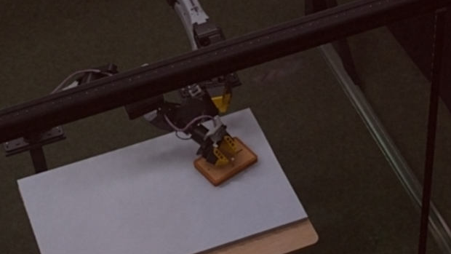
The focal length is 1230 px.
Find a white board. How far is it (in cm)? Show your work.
Position in the image: (105, 208)
Edge pixels: (37, 241), (278, 162)
Apparent size = sqrt((278 - 37)^2 + (241 - 162)^2) = 254 px
True size: about 79.9 cm
Depth = focal length * true size / apparent size = 1230 * 79.9 / 254 = 386.9 cm
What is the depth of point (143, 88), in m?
2.109
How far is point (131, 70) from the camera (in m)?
2.124
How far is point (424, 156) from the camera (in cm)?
461.0
